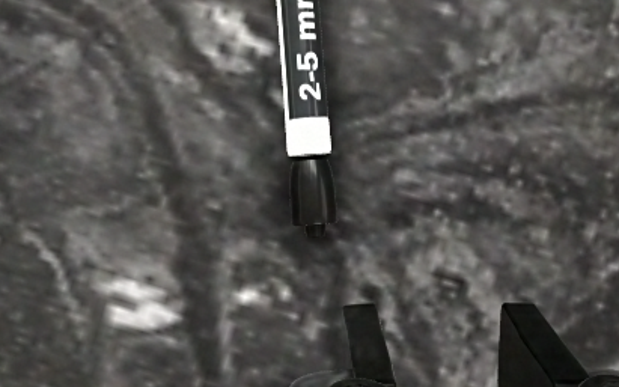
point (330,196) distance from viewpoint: 0.25 m.
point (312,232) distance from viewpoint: 0.26 m.
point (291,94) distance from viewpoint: 0.25 m.
